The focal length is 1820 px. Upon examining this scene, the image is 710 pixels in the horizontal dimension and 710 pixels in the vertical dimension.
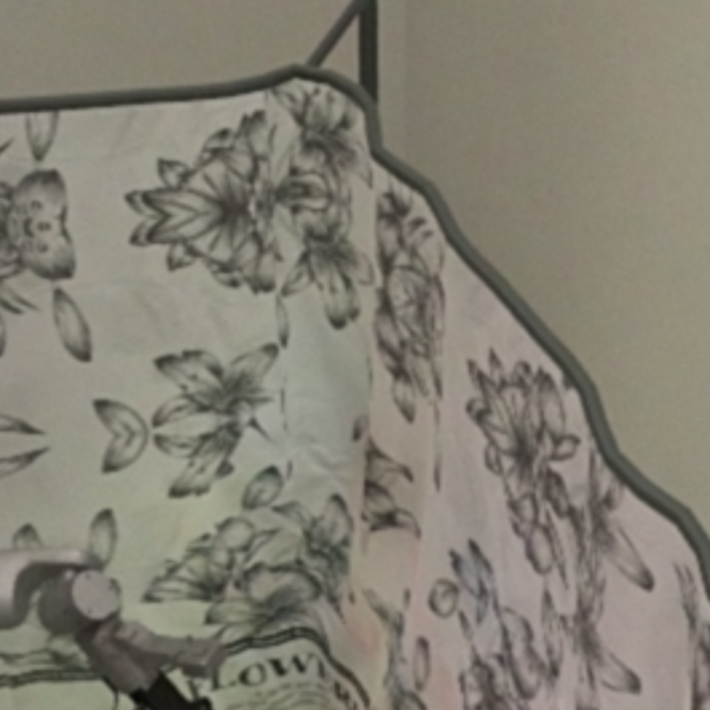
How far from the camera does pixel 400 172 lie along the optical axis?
1.664 meters

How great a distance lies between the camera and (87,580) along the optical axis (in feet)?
6.868

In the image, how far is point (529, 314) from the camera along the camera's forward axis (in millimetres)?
1482

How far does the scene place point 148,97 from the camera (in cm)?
178.3
